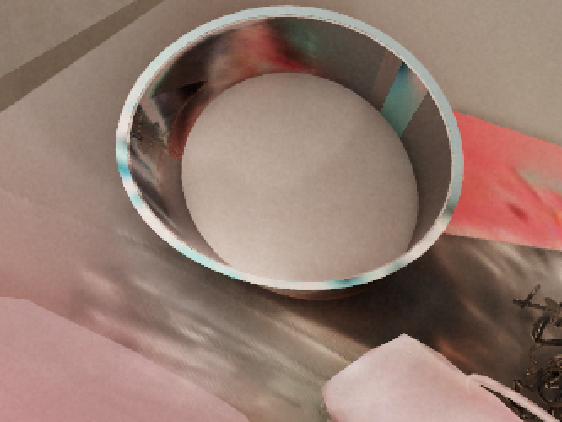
depth of the pink sheet near 522,198	449 cm.
depth of the steel bowl near 340,130	450 cm.
depth of pixel 159,113	446 cm.
depth of pixel 100,178	449 cm.
depth of pixel 108,203	448 cm.
depth of pixel 71,193	449 cm.
